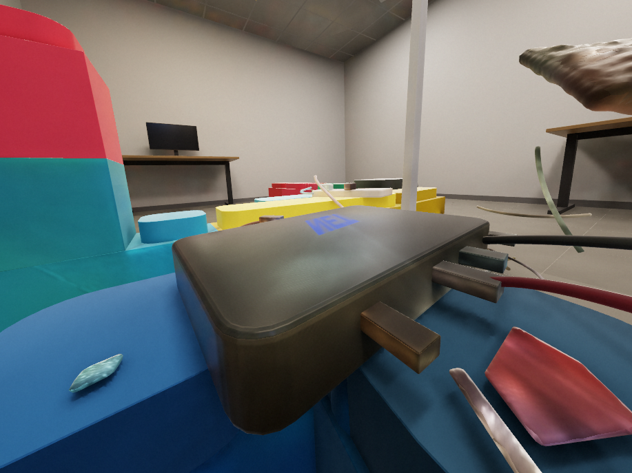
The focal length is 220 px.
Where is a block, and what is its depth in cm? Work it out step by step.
Pixel: (5, 222)
Endpoints: (47, 157), (47, 263)
Size in the image = 263 - 157 = 106 px
Actual size ~ 15.1 cm
Depth = focal length * actual size / size in the image = 220 * 15.1 / 106 = 31.3 cm
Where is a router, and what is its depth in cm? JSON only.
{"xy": [278, 351], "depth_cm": 5.8}
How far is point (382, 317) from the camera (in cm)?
7.6
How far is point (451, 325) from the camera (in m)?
0.104
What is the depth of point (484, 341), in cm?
9.4
